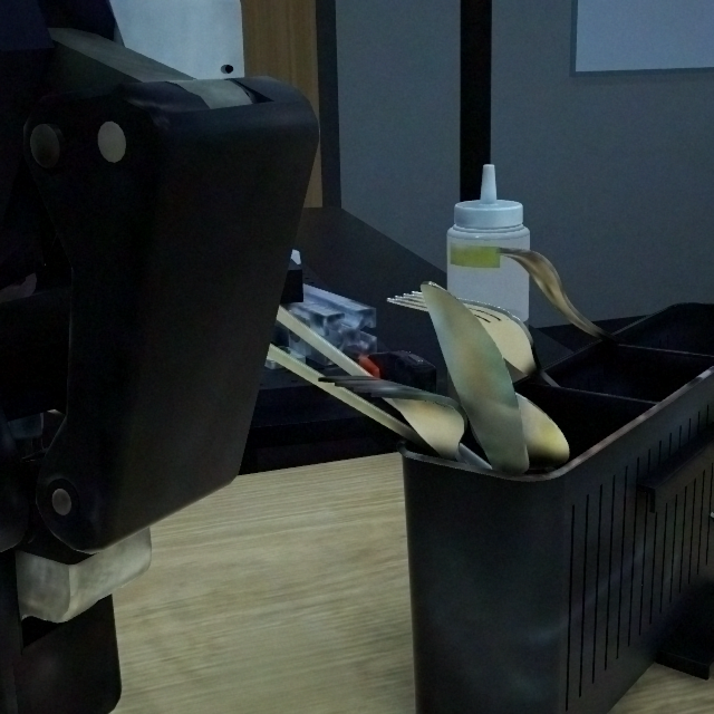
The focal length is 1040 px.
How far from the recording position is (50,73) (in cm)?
12.4

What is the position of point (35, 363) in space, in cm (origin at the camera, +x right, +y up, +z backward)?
(-4.9, -0.1, -15.7)

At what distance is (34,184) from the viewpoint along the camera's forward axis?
0.142 meters

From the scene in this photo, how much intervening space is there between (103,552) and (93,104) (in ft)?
0.218

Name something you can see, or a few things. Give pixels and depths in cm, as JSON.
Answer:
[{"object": "silver fork", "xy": [423, 405], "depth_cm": 31.9}, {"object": "spoon", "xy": [569, 311], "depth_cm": 44.8}, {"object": "knife", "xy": [494, 413], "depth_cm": 28.3}, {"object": "chopsticks", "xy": [295, 324], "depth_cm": 32.6}, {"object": "thin rod", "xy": [300, 370], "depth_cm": 33.3}]

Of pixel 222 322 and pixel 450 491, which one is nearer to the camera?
pixel 222 322

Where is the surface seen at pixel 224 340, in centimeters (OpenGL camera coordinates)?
(-1.6, 0.2, -12.9)

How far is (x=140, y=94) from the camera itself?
0.107m

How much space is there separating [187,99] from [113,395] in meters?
0.035

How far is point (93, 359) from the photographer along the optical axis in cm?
12.1

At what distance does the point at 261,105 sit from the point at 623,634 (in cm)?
31.5

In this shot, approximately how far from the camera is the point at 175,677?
41.6 cm

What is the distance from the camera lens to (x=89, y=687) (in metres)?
0.166

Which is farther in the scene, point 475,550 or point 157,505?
point 475,550

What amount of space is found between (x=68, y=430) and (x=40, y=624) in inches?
2.05

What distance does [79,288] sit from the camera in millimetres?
118

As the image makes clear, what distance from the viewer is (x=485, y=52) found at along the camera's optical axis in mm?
1042
